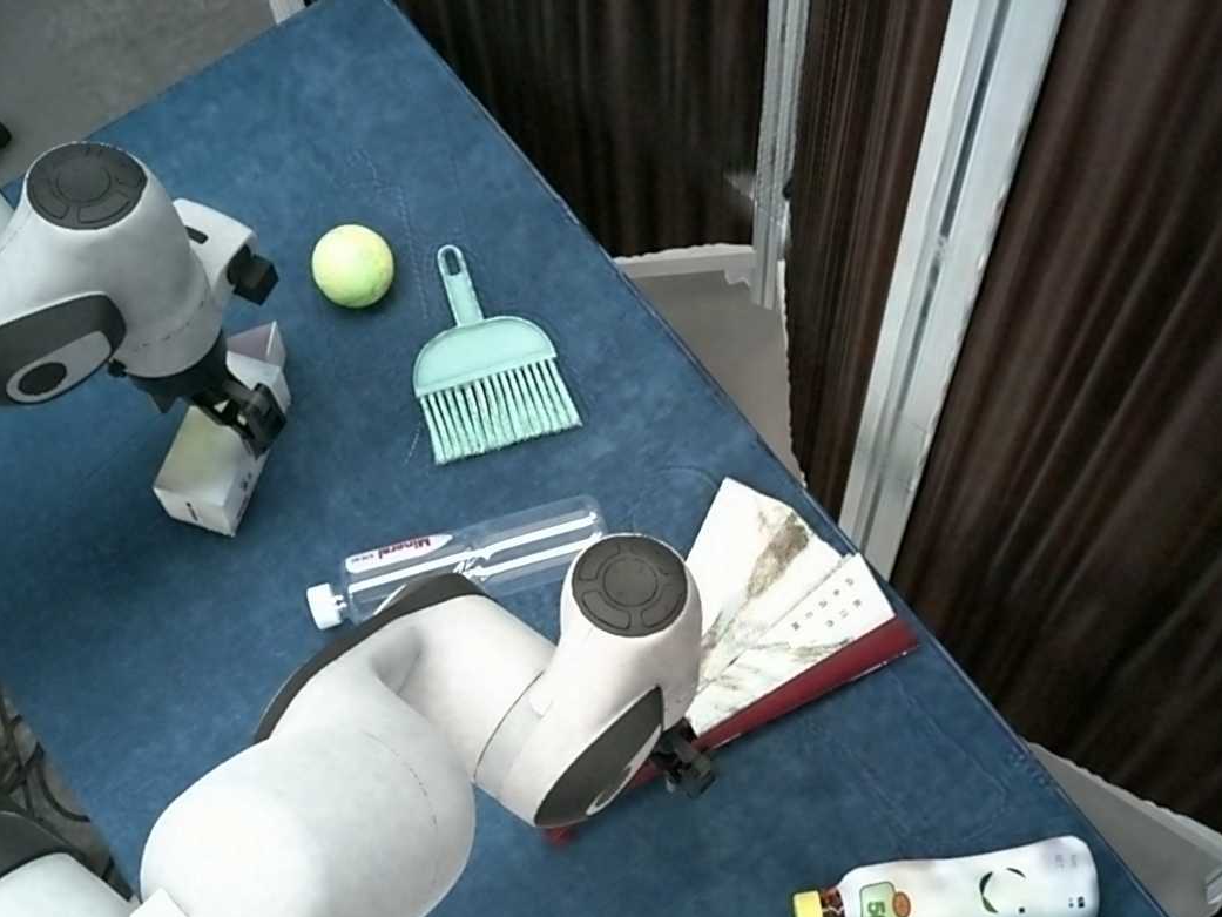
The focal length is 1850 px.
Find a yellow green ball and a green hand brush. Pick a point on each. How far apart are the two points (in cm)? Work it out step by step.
Yellow green ball: at (345, 280), depth: about 151.2 cm
Green hand brush: at (493, 352), depth: about 154.2 cm
Gap in the image plane: about 13.0 cm
Depth gap = 154.2 - 151.2 = 3.0 cm
Straight-line distance = sqrt(gap in the image plane^2 + depth gap^2) = sqrt(13.0^2 + 3.0^2) = 13.3 cm
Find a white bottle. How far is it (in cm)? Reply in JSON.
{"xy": [1050, 878], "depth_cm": 133.3}
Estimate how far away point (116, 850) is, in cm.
139.0
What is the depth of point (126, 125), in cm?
162.4
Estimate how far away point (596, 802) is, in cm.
111.0
